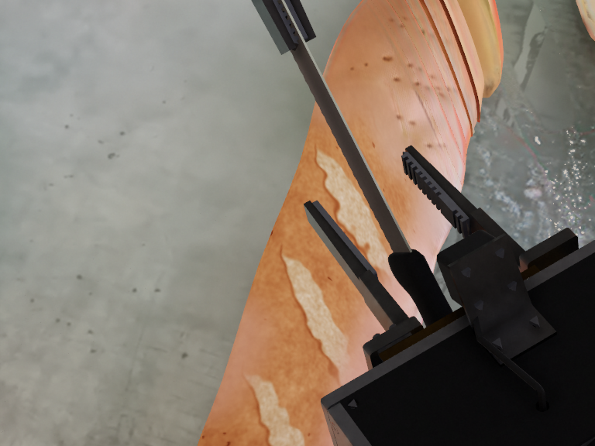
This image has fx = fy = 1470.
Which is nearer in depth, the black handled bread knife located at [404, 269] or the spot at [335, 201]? The black handled bread knife located at [404, 269]
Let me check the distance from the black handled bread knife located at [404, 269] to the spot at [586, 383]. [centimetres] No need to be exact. 13 cm
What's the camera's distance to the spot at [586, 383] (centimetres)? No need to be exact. 57 cm
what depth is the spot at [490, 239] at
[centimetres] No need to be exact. 59 cm
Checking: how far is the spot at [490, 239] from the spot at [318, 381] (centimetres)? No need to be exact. 25 cm
